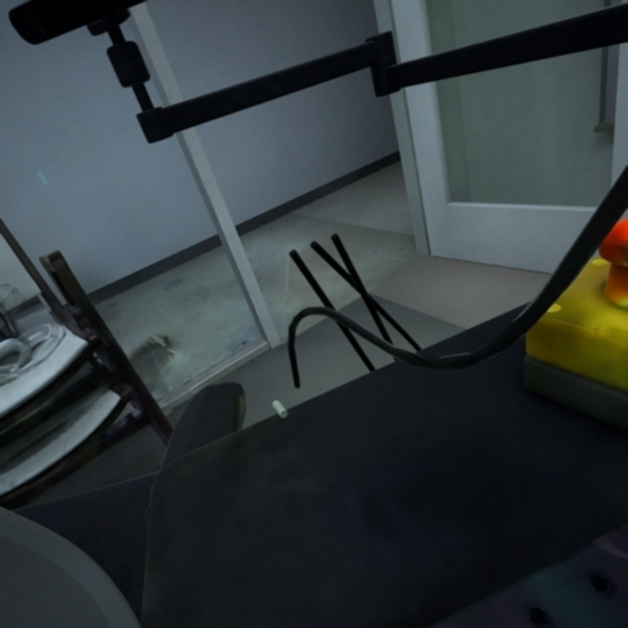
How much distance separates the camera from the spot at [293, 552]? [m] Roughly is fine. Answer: Looks like 0.20 m.
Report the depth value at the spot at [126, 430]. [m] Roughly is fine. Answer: Roughly 1.14 m.
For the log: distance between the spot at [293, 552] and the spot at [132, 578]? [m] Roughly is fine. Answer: About 0.52 m.
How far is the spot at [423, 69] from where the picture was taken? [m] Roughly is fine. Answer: Close to 0.45 m.
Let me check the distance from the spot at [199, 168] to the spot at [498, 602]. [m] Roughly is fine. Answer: Around 1.56 m, point to point.
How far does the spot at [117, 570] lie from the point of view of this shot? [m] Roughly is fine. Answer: 0.61 m.
